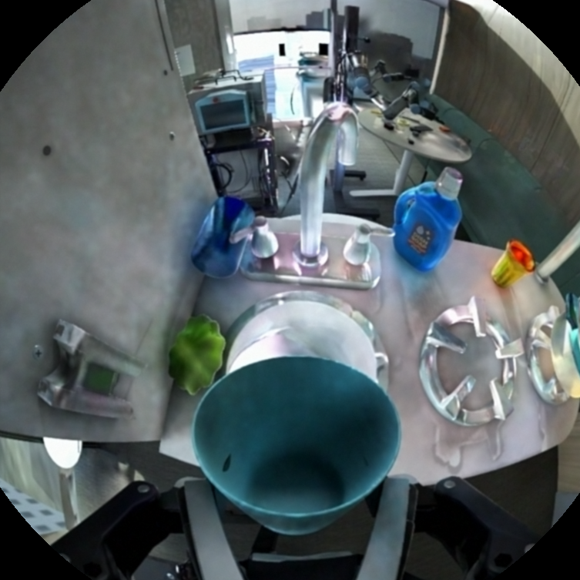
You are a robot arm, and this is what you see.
What's the distance to the dark teal cup at pixel column 303, row 472 from the camera position?
[a] 12.5 centimeters
[b] 22.6 centimeters
Answer: [a] 12.5 centimeters
Estimate the camera's range to the dark equipment at pixel column 214, row 113.
[a] 109.3 centimeters
[b] 165.2 centimeters
[c] 47.8 centimeters
[d] 72.3 centimeters
Answer: [a] 109.3 centimeters
For this image, determine the depth of the small yellow cup at pixel column 515, row 269.
[a] 5.0 centimeters
[b] 10.1 centimeters
[c] 20.6 centimeters
[d] 2.4 centimeters
Answer: [c] 20.6 centimeters
Looking at this photo, what's the depth of the spot at column 440, row 235?
[a] 10.9 centimeters
[b] 71.0 centimeters
[c] 38.0 centimeters
[d] 20.3 centimeters
Answer: [d] 20.3 centimeters
Can you tell how far the blue bottle at pixel column 437, row 216 is from the camera?
[a] 29.7 centimeters
[b] 45.8 centimeters
[c] 19.3 centimeters
[d] 70.5 centimeters
Answer: [c] 19.3 centimeters
